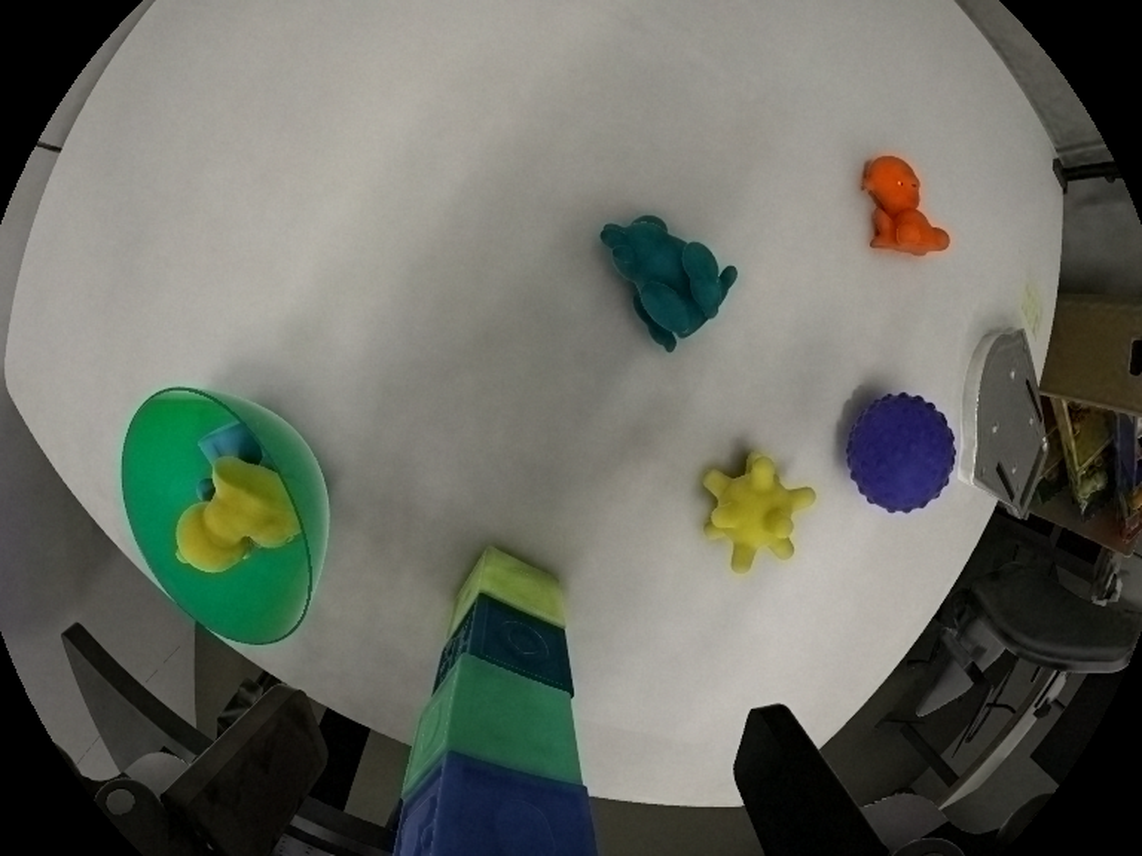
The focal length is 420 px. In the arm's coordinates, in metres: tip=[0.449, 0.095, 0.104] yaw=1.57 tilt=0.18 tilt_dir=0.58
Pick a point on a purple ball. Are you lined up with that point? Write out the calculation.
Purple ball: at (912, 474)
Going straight down, the gripper lands at: (525, 465)
Error right in the picture ≈ 0.234 m
Error up in the picture ≈ 0.003 m
Picture right, in the arm's axes = (cos(yaw), sin(yaw)) = (cos(1.57), sin(1.57)) = (0.001, 1.000)
Picture up, in the arm's axes = (-sin(yaw), cos(yaw)) = (-1.000, 0.001)
Move = error right · picture right + error up · picture up = 0.234 · (0.001, 1.000) + 0.003 · (-1.000, 0.001) = (-0.003, 0.234) m
New position = tip + move = (0.449, 0.095) + (-0.003, 0.234) = (0.446, 0.329) m
Distance to move = √((-0.003)² + 0.234²) = 0.234 m
Lined up (within 0.02 m)? 0.234 ≥ 0.02, so no
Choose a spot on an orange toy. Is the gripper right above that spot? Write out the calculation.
Orange toy: at (892, 190)
Going straight down, the gripper lands at: (525, 465)
Error right in the picture ≈ 0.268 m
Error up in the picture ≈ 0.203 m
Picture right, in the arm's axes = (cos(yaw), sin(yaw)) = (cos(1.57), sin(1.57)) = (0.001, 1.000)
Picture up, in the arm's axes = (-sin(yaw), cos(yaw)) = (-1.000, 0.001)
Move = error right · picture right + error up · picture up = 0.268 · (0.001, 1.000) + 0.203 · (-1.000, 0.001) = (-0.203, 0.268) m
New position = tip + move = (0.449, 0.095) + (-0.203, 0.268) = (0.246, 0.363) m
Distance to move = √((-0.203)² + 0.268²) = 0.336 m
Lined up (within 0.02 m)? 0.336 ≥ 0.02, so no
